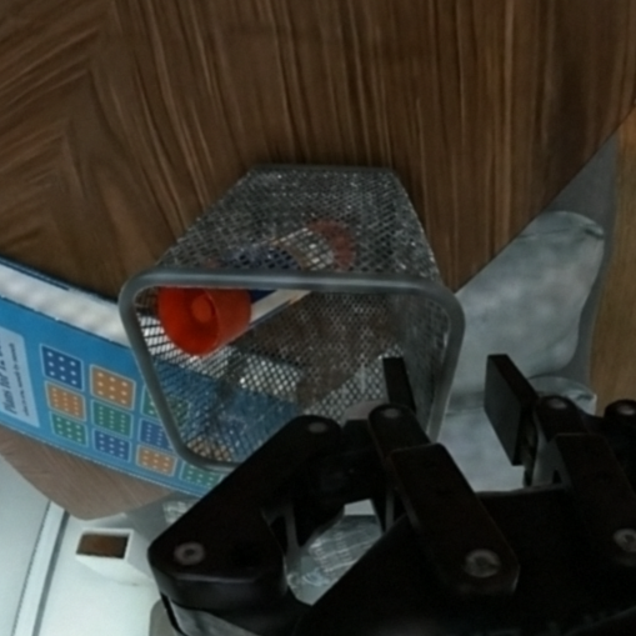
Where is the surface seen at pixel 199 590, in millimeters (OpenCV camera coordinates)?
(-20, 44, 71)

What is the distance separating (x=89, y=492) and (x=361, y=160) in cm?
45.8

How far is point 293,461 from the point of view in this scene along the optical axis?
0.103 meters

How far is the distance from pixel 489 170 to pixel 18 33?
233 mm

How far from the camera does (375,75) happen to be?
0.188 metres

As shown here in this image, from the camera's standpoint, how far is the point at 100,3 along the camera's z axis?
6.83 inches

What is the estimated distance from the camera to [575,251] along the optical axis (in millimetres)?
614

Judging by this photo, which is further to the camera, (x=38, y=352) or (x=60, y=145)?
(x=38, y=352)

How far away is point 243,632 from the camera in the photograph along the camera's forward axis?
7.0 cm

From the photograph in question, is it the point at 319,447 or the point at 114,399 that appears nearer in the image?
the point at 319,447

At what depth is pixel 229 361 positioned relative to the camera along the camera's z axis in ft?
0.737

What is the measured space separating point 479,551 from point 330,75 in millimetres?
184

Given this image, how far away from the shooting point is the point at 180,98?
202mm

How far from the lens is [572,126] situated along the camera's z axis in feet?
0.617

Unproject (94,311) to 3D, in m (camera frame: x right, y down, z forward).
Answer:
(-0.135, -0.004, 0.281)

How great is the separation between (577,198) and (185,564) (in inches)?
33.17

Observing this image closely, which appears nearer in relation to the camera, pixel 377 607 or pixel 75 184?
pixel 377 607

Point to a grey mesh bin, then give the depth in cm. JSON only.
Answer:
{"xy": [427, 332], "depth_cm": 16.7}
